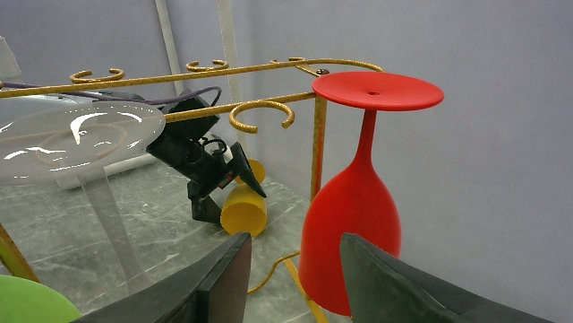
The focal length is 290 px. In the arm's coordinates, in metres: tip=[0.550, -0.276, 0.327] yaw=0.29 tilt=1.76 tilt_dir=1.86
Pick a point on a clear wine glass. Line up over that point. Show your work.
Clear wine glass: at (62, 148)
Spot straight below the gripper: below the picture
Error right in the picture ~ -0.084 m
Error up in the picture ~ 0.008 m
Picture right, in the arm's axes = (cos(yaw), sin(yaw)) = (cos(0.29), sin(0.29)) = (0.958, 0.286)
Picture up, in the arm's axes = (-sin(yaw), cos(yaw)) = (-0.286, 0.958)
Move = error right * picture right + error up * picture up = -0.084 * (0.958, 0.286) + 0.008 * (-0.286, 0.958) = (-0.083, -0.016) m
Goal = tip + move = (0.550, -0.276) + (-0.083, -0.016) = (0.467, -0.292) m
Length of the move = sqrt((-0.083)**2 + (-0.016)**2) = 0.085 m
Lined up before moving (within 0.02 m)? 0.085 >= 0.02, so no
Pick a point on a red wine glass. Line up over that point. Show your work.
Red wine glass: at (333, 213)
Spot straight below the gripper: below the picture
Error right in the picture ~ 0.027 m
Error up in the picture ~ 0.073 m
Picture right, in the arm's axes = (cos(yaw), sin(yaw)) = (cos(0.29), sin(0.29)) = (0.958, 0.286)
Picture up, in the arm's axes = (-sin(yaw), cos(yaw)) = (-0.286, 0.958)
Move = error right * picture right + error up * picture up = 0.027 * (0.958, 0.286) + 0.073 * (-0.286, 0.958) = (0.005, 0.078) m
Goal = tip + move = (0.550, -0.276) + (0.005, 0.078) = (0.555, -0.198) m
Length of the move = sqrt(0.005**2 + 0.078**2) = 0.078 m
Lined up before moving (within 0.02 m)? 0.078 >= 0.02, so no
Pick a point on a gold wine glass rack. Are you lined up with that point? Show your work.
Gold wine glass rack: at (83, 82)
Spot straight below the gripper: below the picture
Error right in the picture ~ -0.140 m
Error up in the picture ~ 0.111 m
Picture right, in the arm's axes = (cos(yaw), sin(yaw)) = (cos(0.29), sin(0.29)) = (0.958, 0.286)
Picture up, in the arm's axes = (-sin(yaw), cos(yaw)) = (-0.286, 0.958)
Move = error right * picture right + error up * picture up = -0.140 * (0.958, 0.286) + 0.111 * (-0.286, 0.958) = (-0.166, 0.066) m
Goal = tip + move = (0.550, -0.276) + (-0.166, 0.066) = (0.384, -0.210) m
Length of the move = sqrt((-0.166)**2 + 0.066**2) = 0.179 m
Lined up (within 0.02 m)? 0.179 >= 0.02, so no
